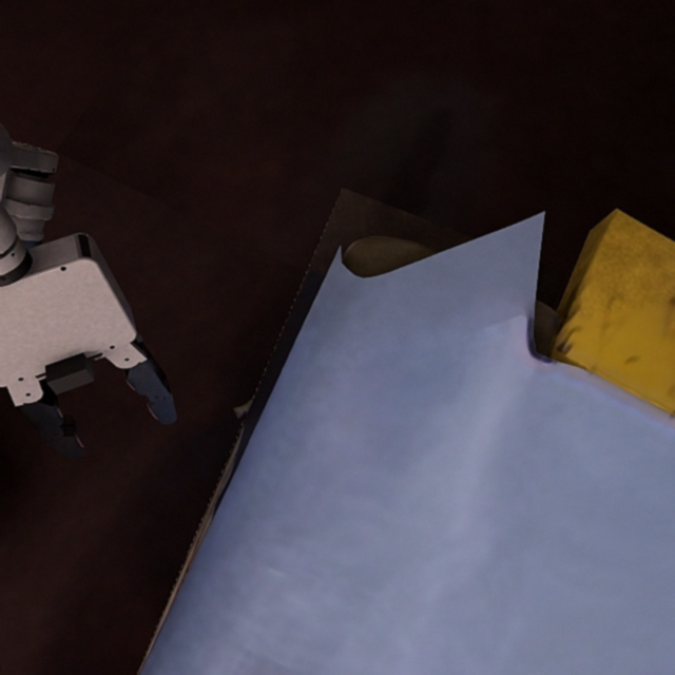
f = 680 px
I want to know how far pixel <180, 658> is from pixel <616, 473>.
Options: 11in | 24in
24in
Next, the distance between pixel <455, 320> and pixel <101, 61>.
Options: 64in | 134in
64in
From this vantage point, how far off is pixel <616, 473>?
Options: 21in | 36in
36in
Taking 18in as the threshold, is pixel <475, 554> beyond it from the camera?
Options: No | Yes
Yes
